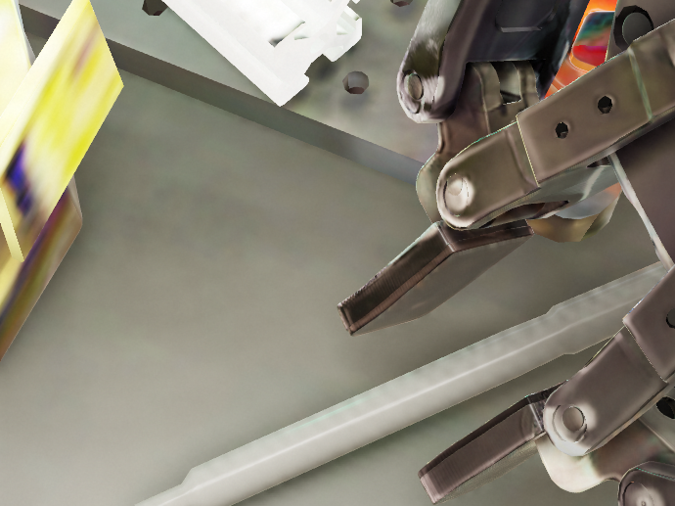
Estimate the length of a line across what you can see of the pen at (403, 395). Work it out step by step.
Actual size ≈ 1.0 cm
Edge pixels: (395, 377), (415, 422)
Apparent size = √((415 - 395)² + (422 - 377)²) = 49 px
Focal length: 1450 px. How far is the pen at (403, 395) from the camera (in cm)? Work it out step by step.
Depth = focal length × actual size / apparent size = 1450 × 1.0 / 49 = 29.6 cm
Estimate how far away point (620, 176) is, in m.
0.23
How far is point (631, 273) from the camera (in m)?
0.31
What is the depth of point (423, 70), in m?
0.26
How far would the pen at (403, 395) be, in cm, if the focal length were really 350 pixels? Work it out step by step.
Depth = focal length × actual size / apparent size = 350 × 1.0 / 49 = 7.1 cm
